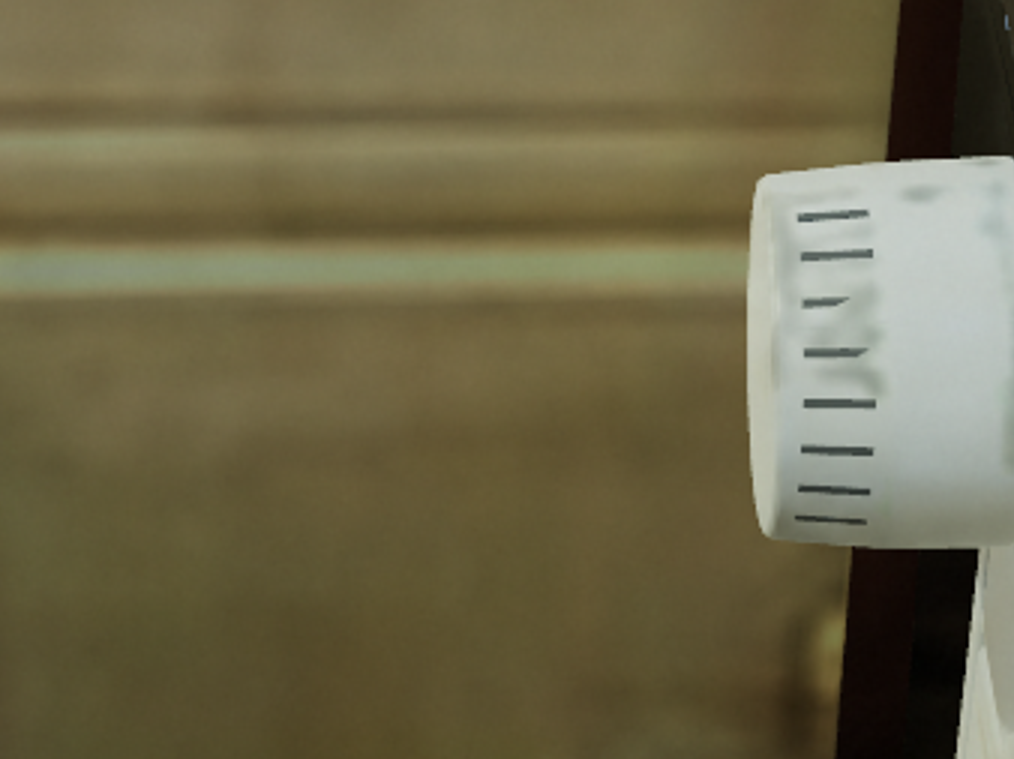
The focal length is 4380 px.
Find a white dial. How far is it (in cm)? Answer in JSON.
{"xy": [868, 292], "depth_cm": 65.8}
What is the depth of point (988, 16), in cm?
160.4
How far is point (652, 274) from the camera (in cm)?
114.4
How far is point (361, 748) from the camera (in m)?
1.248
